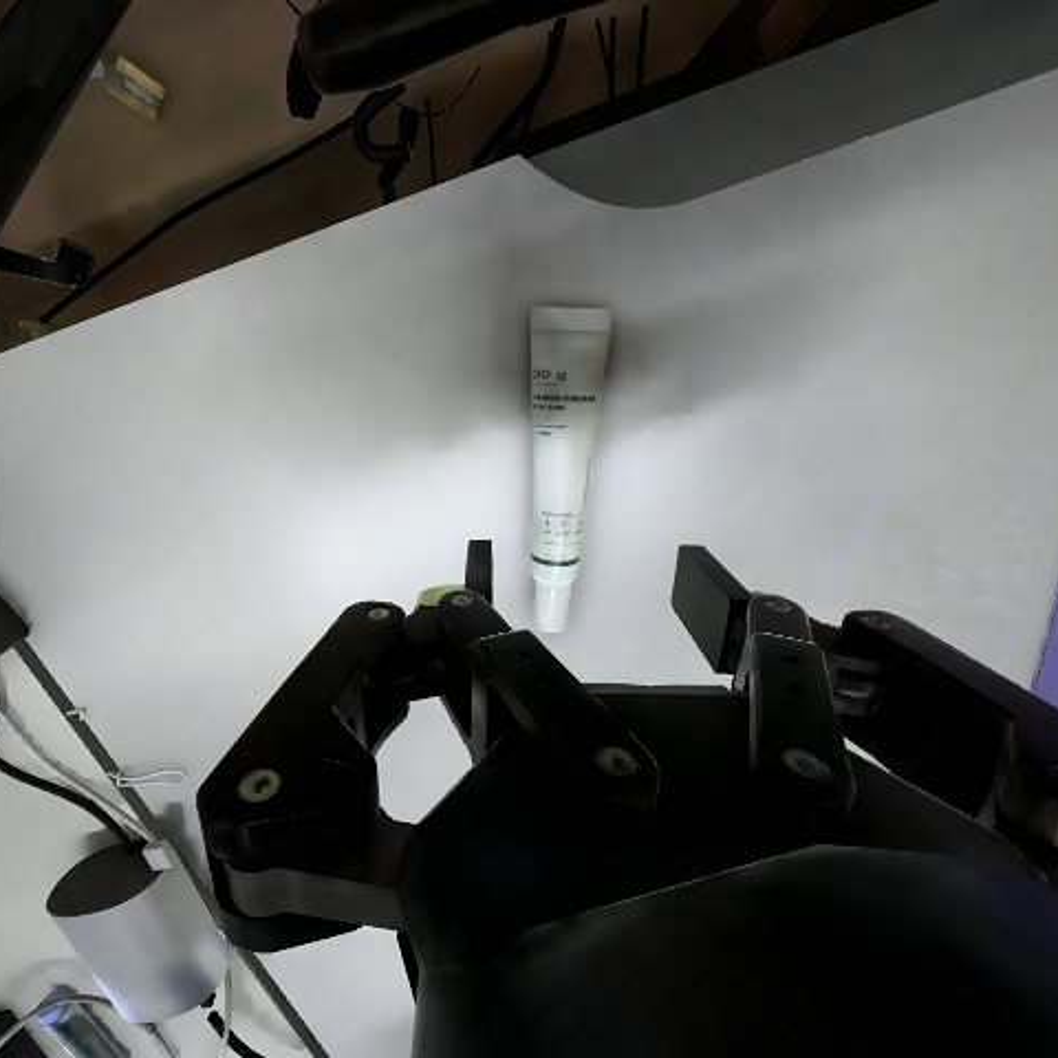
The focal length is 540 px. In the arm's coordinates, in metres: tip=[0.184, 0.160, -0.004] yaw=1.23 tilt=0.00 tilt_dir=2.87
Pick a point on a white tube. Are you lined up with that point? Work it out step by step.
White tube: at (567, 428)
Spot straight below the gripper: (555, 502)
Gap right in the image ≈ 0.004 m
Gap up in the image ≈ 0.031 m
Image right, in the arm's axes = (cos(yaw), sin(yaw)) = (cos(1.23), sin(1.23)) = (0.334, 0.942)
Image up, in the arm's axes = (-sin(yaw), cos(yaw)) = (-0.942, 0.334)
Move = gap right · image right + gap up · image up = 0.004 · (0.334, 0.942) + 0.031 · (-0.942, 0.334) = (-0.028, 0.014) m
Target = tip + move = (0.184, 0.160) + (-0.028, 0.014) = (0.156, 0.174) m
Length of the move = √((-0.028)² + 0.014²) = 0.031 m
Lined up (within 0.02 m)? 0.031 ≥ 0.02, so no
